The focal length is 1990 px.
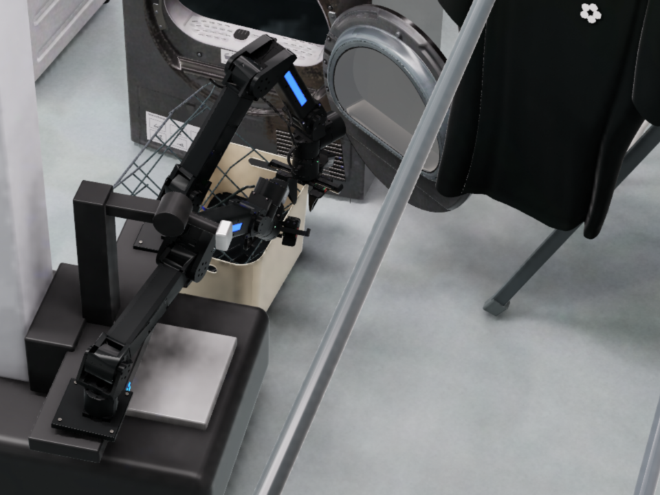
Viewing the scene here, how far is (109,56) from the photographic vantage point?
5083mm

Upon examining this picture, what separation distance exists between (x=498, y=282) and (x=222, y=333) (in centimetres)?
77.6

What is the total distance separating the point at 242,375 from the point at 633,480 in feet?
2.764

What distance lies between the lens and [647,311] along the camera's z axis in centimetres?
445.3

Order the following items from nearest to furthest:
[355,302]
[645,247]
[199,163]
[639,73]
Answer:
[355,302], [639,73], [199,163], [645,247]

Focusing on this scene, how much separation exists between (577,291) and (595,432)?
1.389 feet

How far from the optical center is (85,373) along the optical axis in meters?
3.618

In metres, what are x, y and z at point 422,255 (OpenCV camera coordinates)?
(0.213, 0.018, 4.569)

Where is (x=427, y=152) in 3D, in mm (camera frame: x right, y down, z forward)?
(129, -125, 2630)

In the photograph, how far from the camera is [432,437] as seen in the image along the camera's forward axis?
4.166 metres

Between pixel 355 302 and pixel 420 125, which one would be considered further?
pixel 420 125

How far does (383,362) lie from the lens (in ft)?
14.174

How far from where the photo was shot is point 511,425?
4196 millimetres

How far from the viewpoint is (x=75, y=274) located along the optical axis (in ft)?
12.856

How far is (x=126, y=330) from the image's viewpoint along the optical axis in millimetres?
3613

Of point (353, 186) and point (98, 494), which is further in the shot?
point (353, 186)

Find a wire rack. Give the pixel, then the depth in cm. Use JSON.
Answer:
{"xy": [170, 113], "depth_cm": 443.6}

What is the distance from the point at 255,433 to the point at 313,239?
60.9 cm
